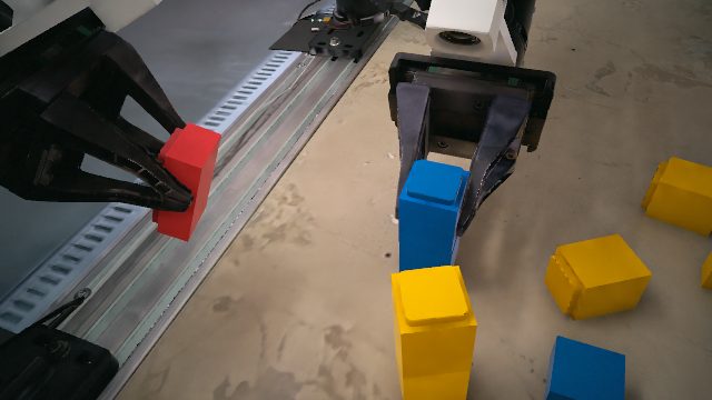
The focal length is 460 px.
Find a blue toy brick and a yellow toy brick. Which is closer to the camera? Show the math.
Blue toy brick: pixel (423, 222), depth: about 25.7 cm
Yellow toy brick: pixel (691, 209), depth: about 30.5 cm
Comparison: 25.7 < 30.5
Closer: blue toy brick
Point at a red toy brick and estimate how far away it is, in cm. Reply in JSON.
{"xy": [191, 143], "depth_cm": 25.1}
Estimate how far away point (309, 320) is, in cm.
29.0
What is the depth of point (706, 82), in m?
0.447
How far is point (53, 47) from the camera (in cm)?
22.5
